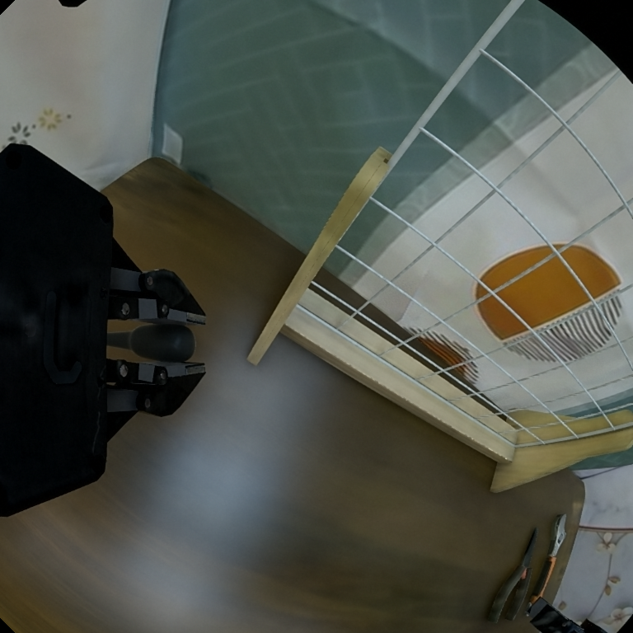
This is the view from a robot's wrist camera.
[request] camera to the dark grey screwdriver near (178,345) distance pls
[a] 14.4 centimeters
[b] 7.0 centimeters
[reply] a
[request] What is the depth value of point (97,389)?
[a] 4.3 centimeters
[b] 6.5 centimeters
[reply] b
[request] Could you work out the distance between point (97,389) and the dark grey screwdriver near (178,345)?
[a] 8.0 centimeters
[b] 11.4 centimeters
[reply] a
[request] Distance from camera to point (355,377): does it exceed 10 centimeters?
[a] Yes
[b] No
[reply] a
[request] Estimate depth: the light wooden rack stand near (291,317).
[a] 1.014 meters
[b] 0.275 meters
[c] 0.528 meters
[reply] b
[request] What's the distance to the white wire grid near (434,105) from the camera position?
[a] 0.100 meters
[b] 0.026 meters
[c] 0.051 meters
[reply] a
